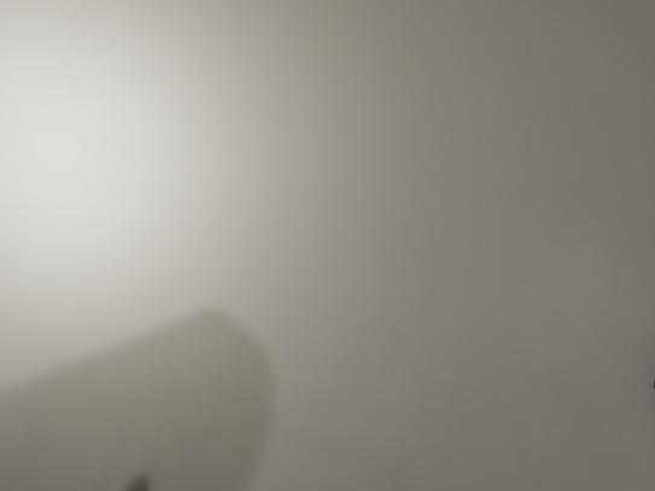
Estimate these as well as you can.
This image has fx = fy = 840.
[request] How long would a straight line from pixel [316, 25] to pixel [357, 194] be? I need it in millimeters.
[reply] 35 mm.
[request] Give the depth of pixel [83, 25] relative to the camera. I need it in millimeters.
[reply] 164 mm.
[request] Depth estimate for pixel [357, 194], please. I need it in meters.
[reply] 0.157 m.
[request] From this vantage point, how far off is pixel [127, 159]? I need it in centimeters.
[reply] 15.8 cm.
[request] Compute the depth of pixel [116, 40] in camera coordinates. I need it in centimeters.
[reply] 16.3 cm.
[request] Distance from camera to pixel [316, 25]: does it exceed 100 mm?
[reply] Yes.
